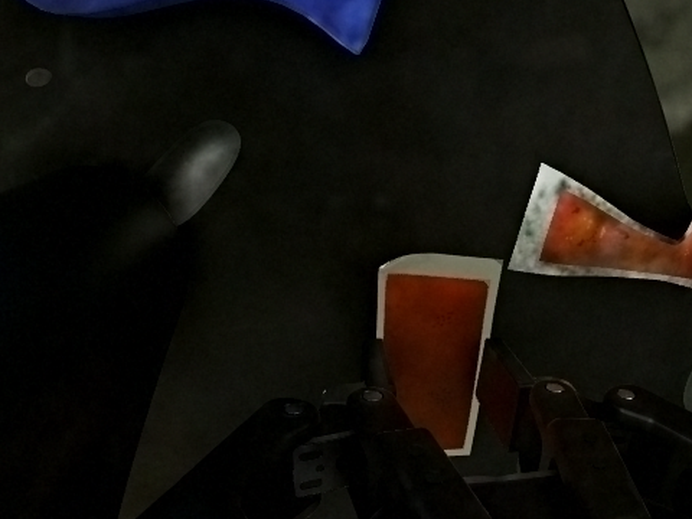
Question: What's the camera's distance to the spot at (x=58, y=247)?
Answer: 9.6 cm

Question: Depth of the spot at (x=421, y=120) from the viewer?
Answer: 15.5 cm

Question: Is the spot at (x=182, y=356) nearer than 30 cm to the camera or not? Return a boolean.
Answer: True

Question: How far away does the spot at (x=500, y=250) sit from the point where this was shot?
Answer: 17.2 cm

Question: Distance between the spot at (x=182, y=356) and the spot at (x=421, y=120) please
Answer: 11.5 cm

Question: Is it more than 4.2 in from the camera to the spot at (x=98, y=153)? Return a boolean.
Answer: True

